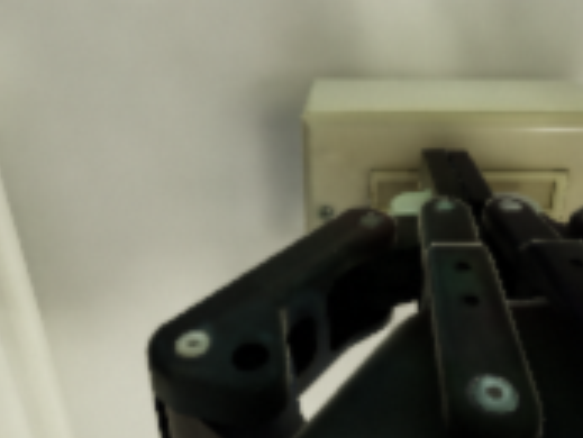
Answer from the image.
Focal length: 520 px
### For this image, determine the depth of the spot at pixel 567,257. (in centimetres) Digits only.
9.2

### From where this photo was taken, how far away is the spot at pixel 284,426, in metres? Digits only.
0.084

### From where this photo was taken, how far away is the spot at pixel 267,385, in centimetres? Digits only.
8.0

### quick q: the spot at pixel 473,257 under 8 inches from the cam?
yes

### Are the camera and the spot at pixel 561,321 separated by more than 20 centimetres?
no

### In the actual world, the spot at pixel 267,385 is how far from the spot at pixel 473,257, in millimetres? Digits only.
42

